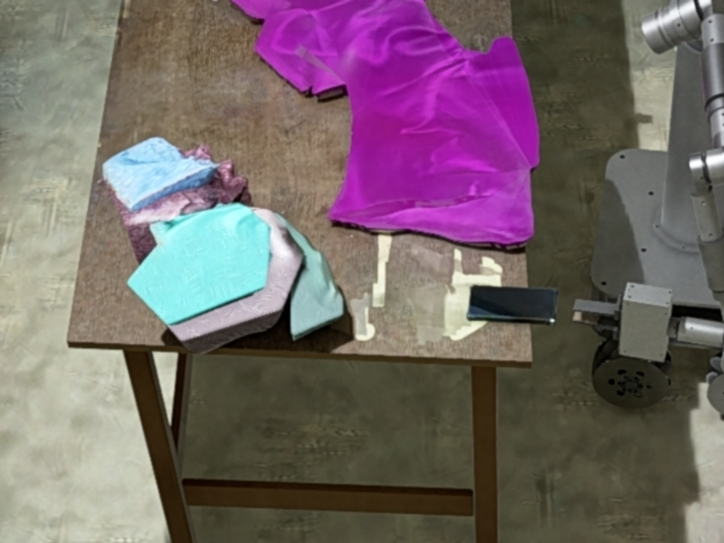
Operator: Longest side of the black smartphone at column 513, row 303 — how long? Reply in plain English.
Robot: At full length, the black smartphone at column 513, row 303 measures close to 0.16 m.
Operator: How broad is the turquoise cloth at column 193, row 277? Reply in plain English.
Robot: The real-world width of the turquoise cloth at column 193, row 277 is close to 0.27 m.
